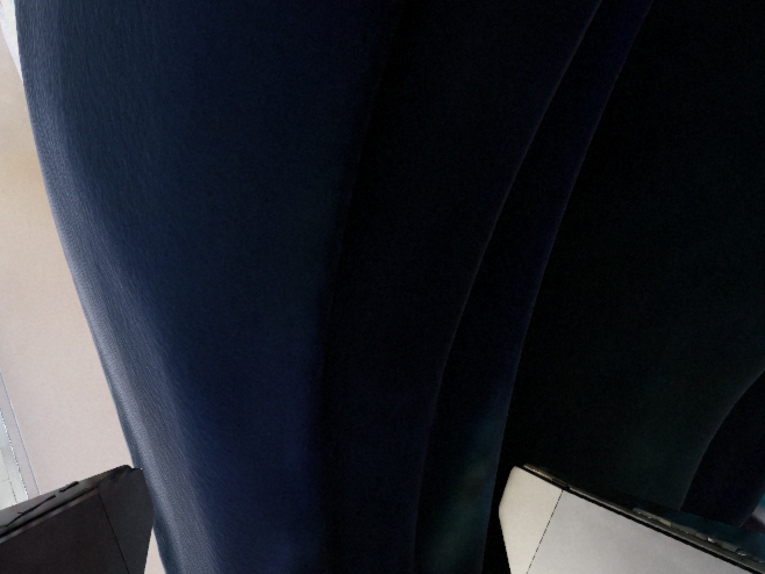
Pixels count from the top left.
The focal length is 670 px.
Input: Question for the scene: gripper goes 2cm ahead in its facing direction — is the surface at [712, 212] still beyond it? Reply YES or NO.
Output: YES
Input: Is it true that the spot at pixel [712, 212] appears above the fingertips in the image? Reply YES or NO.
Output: YES.
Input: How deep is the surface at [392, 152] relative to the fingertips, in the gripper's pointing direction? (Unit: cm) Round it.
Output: The surface at [392, 152] is 1cm ahead.
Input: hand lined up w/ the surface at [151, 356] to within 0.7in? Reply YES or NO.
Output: NO
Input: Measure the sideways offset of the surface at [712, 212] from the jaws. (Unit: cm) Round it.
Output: Roughly 6cm right.
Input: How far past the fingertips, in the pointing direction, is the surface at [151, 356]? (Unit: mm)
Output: About 21mm along the axis.
